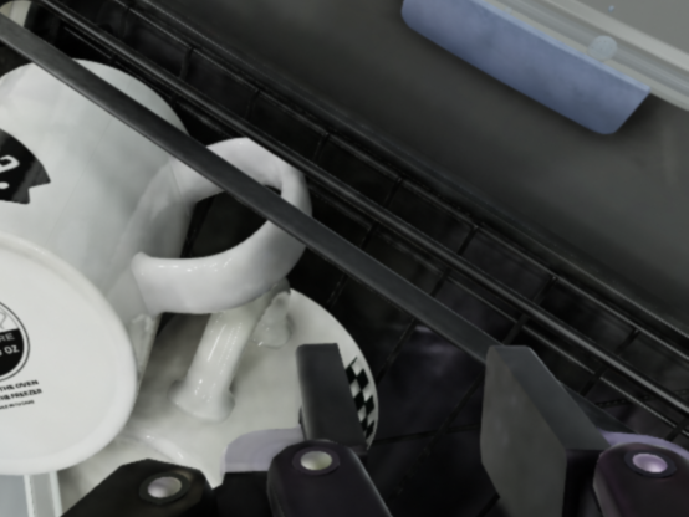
- Homework: in the wrist camera image, how far above or below the gripper axis is point (317, 73)?
- up 29 millimetres
- gap between jaw tips and the black dish rack near (408, 296)?
- 70 millimetres
- So how far away from us is the white mug near (18, 351) in this picture?
- 259 millimetres
- fingertips to point (317, 73), forward component along the tool axis only?
- 207 millimetres
